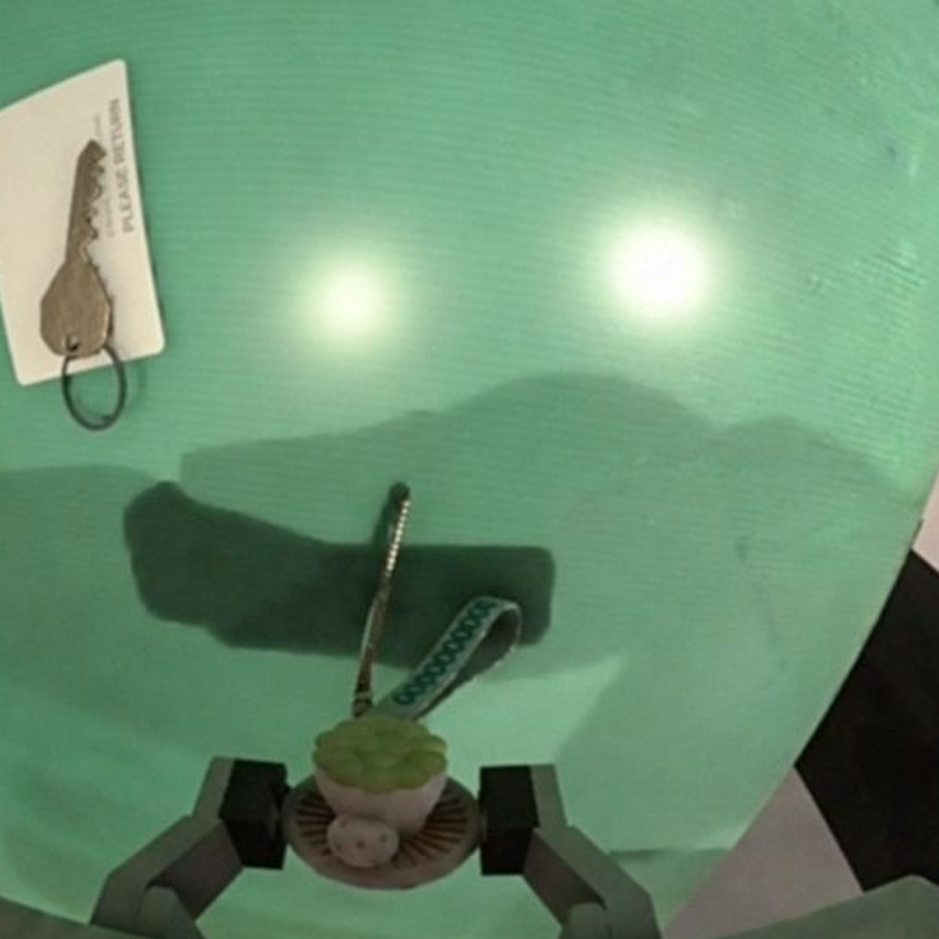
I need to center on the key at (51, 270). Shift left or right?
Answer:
In the photo, the key at (51, 270) is found to the left of the gripper.
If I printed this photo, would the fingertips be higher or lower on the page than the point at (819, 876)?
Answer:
The fingertips are higher in the photo.
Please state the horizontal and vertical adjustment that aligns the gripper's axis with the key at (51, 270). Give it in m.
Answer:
To center the key at (51, 270) on the tool axis, the gripper moves 0.097 m left and 0.102 m up.
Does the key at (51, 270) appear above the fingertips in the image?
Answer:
Yes.
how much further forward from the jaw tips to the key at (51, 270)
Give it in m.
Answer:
Projected onto the approach axis, the distance from the fingertips to the key at (51, 270) comes to 0.072 m.
